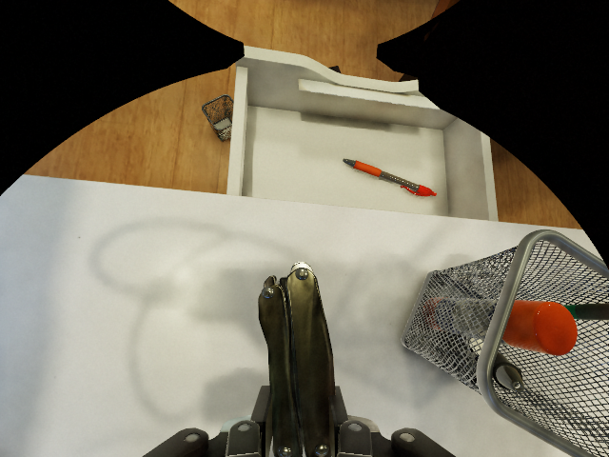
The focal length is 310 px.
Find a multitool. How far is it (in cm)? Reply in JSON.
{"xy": [311, 351], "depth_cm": 15.2}
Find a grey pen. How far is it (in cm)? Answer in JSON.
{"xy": [400, 181], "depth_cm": 42.7}
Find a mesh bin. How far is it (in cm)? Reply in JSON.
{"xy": [505, 303], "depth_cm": 15.0}
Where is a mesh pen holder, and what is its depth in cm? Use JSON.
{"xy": [223, 126], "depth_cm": 103.0}
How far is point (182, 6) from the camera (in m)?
1.092
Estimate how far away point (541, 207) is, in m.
1.206
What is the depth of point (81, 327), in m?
0.211
